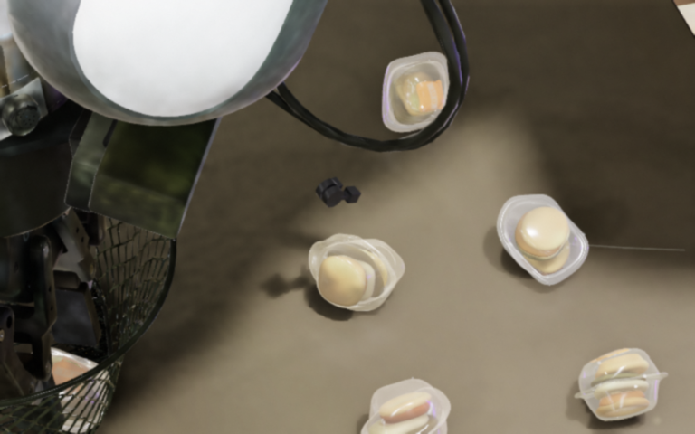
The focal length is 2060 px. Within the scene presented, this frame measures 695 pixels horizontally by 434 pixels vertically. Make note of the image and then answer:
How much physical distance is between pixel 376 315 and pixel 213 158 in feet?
0.438

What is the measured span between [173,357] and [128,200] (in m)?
0.228

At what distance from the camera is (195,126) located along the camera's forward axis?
801mm

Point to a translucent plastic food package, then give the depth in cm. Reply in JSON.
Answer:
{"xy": [557, 248], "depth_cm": 101.1}

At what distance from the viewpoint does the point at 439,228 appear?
1.053m

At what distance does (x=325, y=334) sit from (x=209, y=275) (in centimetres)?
6.8

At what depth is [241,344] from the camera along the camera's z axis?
99.8cm

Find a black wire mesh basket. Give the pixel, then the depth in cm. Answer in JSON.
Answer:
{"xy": [138, 325], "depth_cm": 89.5}

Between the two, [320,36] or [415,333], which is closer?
[415,333]

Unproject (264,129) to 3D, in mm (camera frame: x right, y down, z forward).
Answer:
(-44, -46, 1094)

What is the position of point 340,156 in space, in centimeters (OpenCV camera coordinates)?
(-0.4, -3.2, 108.3)

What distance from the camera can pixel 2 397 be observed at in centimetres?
87.2

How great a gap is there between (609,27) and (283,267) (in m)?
0.256

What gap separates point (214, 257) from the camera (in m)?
1.034

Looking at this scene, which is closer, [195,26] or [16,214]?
[195,26]

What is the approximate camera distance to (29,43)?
0.685 meters

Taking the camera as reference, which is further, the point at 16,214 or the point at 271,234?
the point at 271,234

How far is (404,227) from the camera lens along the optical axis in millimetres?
1052

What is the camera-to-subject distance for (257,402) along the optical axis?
97.5 centimetres
